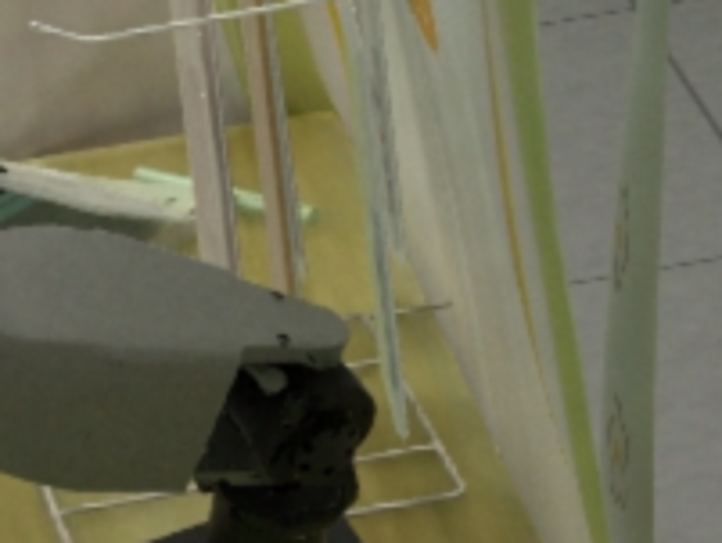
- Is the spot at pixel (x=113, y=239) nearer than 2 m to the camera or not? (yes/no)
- No.
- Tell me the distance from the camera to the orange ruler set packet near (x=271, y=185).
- 3.67 m.
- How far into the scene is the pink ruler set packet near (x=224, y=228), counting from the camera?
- 3.65 m.
